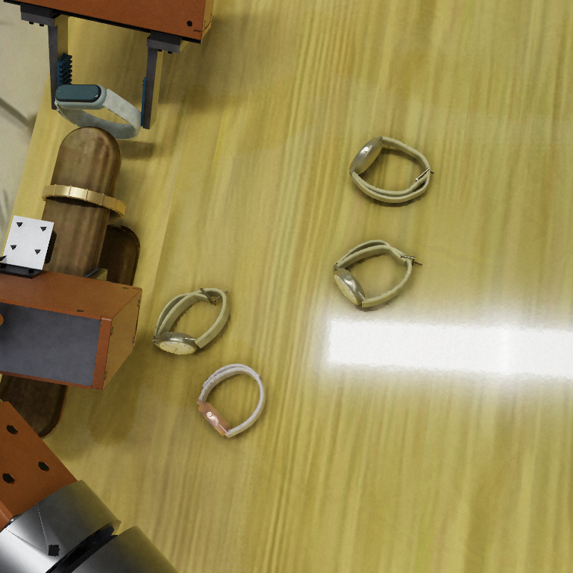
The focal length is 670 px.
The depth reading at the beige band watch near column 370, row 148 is 0.528m.
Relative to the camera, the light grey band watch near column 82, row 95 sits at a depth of 0.536m.
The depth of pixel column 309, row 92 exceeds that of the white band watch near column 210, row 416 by 0.080m.
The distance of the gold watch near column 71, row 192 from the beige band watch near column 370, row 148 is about 0.238m.
